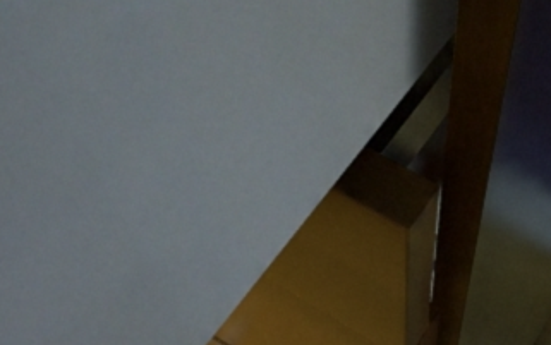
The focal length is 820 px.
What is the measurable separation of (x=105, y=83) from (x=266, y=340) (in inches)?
15.55

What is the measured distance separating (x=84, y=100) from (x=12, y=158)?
1.3 centimetres

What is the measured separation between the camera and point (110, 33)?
0.386 ft

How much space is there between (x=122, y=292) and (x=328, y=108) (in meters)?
0.064

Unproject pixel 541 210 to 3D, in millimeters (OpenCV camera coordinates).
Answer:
(130, 18, 385)

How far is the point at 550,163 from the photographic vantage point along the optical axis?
13.15 inches

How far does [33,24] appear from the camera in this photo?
10.6cm

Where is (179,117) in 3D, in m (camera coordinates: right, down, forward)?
(-0.015, -0.009, 0.141)

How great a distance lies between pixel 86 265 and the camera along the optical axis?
14.0 centimetres

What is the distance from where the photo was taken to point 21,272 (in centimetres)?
12.7

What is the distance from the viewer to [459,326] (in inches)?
13.37

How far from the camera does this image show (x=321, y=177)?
20.6cm

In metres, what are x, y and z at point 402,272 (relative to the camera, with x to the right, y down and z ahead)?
(0.040, 0.031, 0.254)

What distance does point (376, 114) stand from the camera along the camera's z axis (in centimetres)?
21.6

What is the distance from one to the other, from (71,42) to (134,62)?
0.014 meters

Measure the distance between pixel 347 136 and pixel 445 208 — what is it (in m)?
0.075

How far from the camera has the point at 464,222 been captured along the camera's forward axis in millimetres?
267
